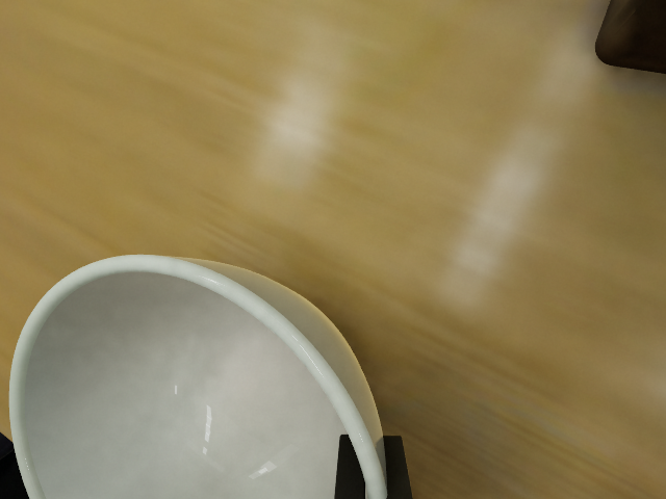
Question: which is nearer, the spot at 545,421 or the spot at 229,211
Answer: spot at 545,421

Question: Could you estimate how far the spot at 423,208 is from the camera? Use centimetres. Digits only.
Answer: 13.9

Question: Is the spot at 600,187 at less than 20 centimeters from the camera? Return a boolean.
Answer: True

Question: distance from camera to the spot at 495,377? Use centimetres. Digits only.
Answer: 13.2

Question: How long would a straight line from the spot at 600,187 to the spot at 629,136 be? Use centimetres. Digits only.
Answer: 2.3

